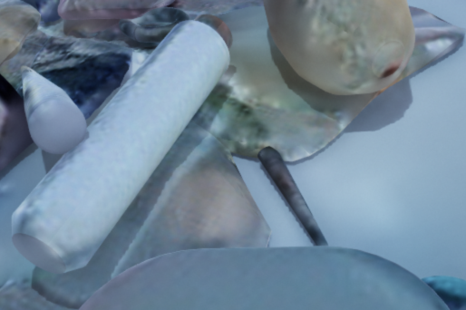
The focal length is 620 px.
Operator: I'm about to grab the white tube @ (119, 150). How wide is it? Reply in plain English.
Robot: It measures about 2.3 centimetres.
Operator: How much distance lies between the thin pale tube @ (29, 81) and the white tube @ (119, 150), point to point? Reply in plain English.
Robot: Somewhere around 5.3 centimetres.
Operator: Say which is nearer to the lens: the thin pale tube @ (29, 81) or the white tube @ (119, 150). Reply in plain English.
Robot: The white tube is closest.
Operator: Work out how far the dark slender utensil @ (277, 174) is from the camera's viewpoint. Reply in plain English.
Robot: 19.1 centimetres.
